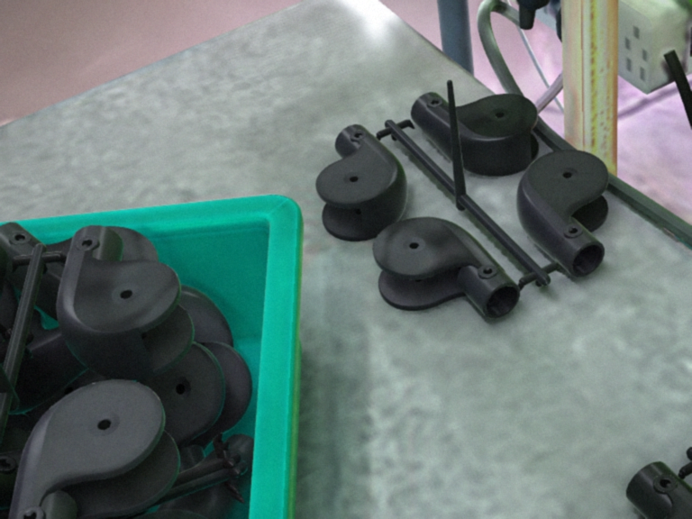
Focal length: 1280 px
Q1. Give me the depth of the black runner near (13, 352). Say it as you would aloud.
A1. four hundred seventy-three millimetres

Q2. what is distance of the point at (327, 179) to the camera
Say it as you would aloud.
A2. six hundred sixty-one millimetres

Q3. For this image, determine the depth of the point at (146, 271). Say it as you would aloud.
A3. four hundred eighty-one millimetres

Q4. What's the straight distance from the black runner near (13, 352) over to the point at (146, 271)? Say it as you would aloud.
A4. fifty-seven millimetres

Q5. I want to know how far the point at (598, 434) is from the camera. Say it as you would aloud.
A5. five hundred fifty millimetres

